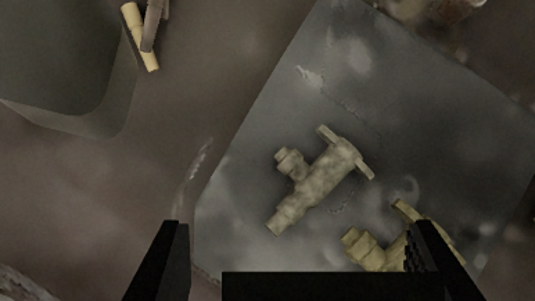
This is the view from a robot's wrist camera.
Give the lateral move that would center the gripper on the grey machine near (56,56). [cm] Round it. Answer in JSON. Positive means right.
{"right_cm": -9}

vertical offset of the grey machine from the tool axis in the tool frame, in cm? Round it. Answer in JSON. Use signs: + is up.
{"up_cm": 4}

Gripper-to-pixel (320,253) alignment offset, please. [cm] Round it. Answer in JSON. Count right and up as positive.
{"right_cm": 1, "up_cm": -4}

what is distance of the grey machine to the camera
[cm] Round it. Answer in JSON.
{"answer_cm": 27}

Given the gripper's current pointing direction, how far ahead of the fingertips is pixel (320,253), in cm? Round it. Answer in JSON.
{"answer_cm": 8}

